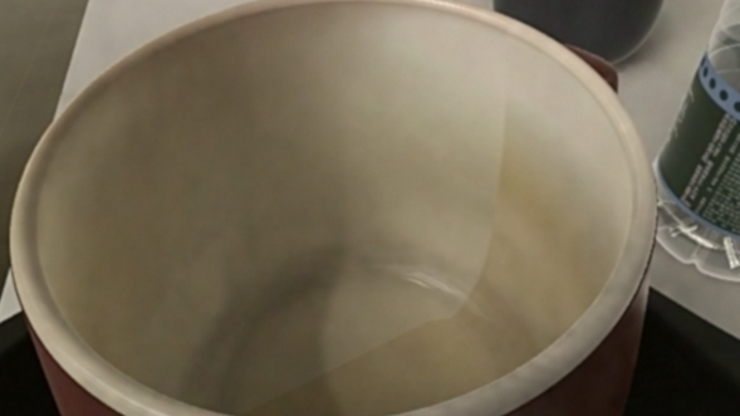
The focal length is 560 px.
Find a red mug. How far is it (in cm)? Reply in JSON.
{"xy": [440, 260], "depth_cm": 15.0}
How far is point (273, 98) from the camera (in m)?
0.12
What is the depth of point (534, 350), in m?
0.13
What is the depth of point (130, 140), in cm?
9.3
